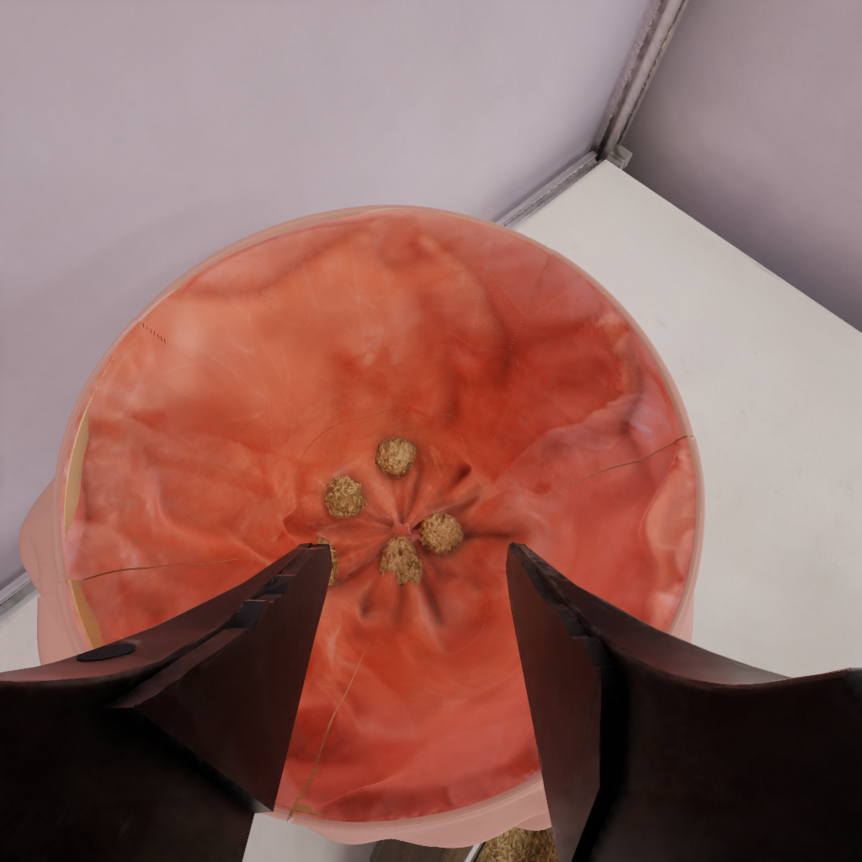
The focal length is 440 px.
Input: What is the distance that the fingertips are from the trash bin at (77, 478)? Roughly is fine.
Output: The fingertips are 13 cm from the trash bin at (77, 478).
Input: tool tip to point (327, 477), distance please
Roughly is fine.
Output: 25 cm.
Input: Does the TCP fall short of point (199, 501) after 10 cm along its heading?
Output: Nope.
Input: How far left or right should I steer the arm to line up with point (319, 492)? Roughly is fine.
Output: 9 cm to the left, approximately.
Input: Which way is point (199, 501), left or right of the gripper jaws?
Output: Left.
